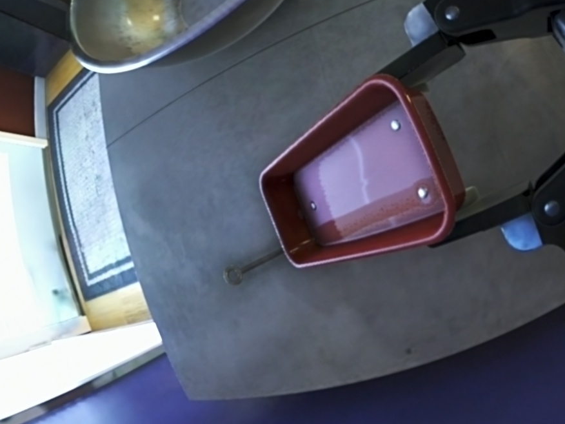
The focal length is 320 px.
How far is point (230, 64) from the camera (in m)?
0.20
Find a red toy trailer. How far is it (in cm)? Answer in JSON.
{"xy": [410, 197], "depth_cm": 10.8}
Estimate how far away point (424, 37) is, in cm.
9.1
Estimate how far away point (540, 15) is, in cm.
6.6
